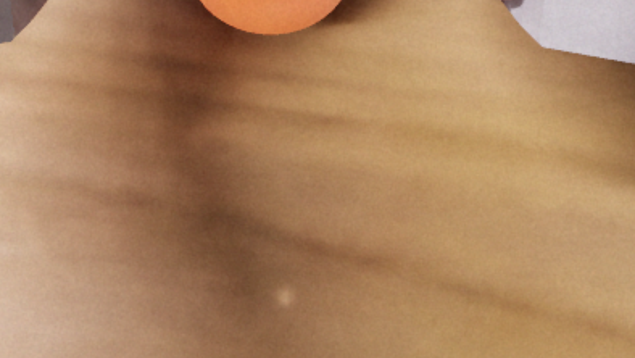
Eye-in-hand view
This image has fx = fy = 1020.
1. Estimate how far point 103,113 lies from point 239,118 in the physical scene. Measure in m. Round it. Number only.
0.02
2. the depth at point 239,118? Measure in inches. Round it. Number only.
6
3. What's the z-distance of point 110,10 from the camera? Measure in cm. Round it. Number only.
16
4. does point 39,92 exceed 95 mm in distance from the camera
yes
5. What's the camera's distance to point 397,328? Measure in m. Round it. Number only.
0.15
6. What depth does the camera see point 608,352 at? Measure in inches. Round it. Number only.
6
